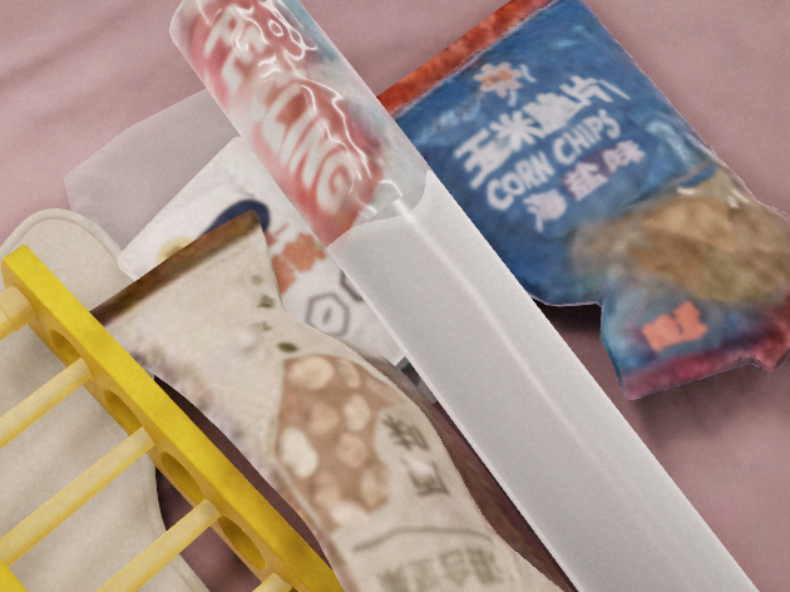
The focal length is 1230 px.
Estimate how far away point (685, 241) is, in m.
0.425
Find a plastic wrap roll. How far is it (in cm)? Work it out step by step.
Position in the image: (385, 252)
Endpoints: (399, 348), (506, 265)
Size in pixels = √((506 - 399)² + (348 - 265)²) = 135 px
Actual size ≈ 4.5 cm
Depth = focal length · actual size / size in pixels = 1230 · 4.5 / 135 = 41.0 cm
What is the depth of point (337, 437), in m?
0.377
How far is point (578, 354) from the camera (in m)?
0.449
